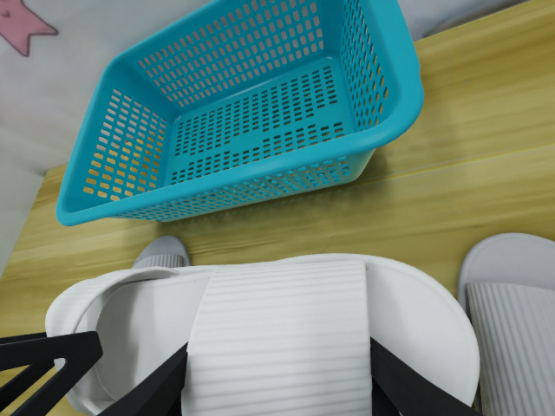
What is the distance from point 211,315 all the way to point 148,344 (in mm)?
102

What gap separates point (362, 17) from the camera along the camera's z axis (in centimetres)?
19.6

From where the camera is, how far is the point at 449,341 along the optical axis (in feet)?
0.328

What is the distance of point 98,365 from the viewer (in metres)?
0.167

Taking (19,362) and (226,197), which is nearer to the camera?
(19,362)

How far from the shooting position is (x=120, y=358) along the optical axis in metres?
0.161

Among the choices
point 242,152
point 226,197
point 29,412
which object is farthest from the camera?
point 242,152

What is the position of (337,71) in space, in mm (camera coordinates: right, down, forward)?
(76, -173, 296)

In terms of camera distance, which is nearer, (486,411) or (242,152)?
(486,411)

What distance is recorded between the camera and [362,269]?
0.323 feet

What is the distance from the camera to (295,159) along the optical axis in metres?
0.151

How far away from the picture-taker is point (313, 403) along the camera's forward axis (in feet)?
0.262

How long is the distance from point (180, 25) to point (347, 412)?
386 mm

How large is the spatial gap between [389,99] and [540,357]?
0.170m

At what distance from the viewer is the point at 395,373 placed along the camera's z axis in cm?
6.6

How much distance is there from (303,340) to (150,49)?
0.385m

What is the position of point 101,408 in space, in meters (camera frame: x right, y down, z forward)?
(-0.121, 0.138, 0.161)
